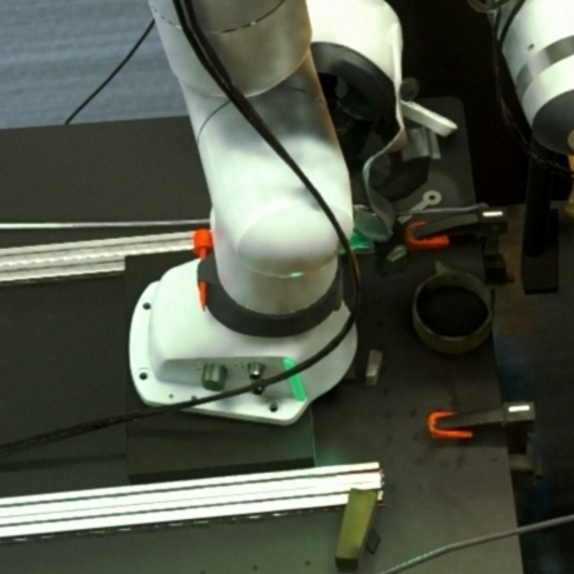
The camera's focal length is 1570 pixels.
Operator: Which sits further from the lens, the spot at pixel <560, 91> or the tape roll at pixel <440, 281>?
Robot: The tape roll at pixel <440, 281>.
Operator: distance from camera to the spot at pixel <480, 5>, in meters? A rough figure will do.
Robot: 1.1 m.
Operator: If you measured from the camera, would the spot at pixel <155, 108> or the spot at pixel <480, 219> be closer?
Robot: The spot at pixel <480, 219>.
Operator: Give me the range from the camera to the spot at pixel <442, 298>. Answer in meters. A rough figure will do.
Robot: 1.6 m.
